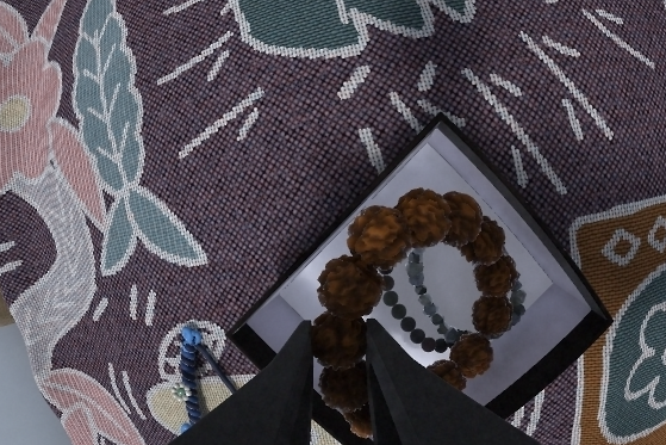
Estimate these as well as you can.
The side-to-side move that centers the gripper on the blue twisted cord is 9.0 centimeters left.
The Euclidean distance from the gripper fingertips to the grey blue bead bracelet at pixel (412,257) is 6.1 centimeters.
To be aimed dead at the blue twisted cord, I should move in my camera view down.
